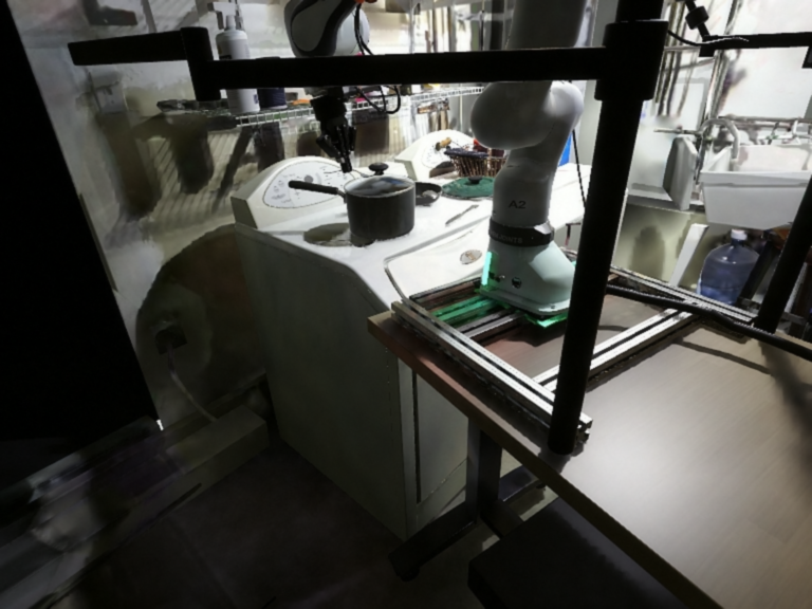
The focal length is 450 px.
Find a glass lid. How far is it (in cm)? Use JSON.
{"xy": [379, 185], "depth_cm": 115.1}
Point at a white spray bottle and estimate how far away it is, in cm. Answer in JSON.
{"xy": [233, 49], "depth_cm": 114.8}
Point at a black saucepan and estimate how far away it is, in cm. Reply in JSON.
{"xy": [366, 209], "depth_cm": 115.3}
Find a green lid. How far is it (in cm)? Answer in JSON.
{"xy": [483, 188], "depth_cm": 152.6}
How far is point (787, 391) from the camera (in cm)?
69.9
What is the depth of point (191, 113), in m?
1.344
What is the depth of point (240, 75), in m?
0.438
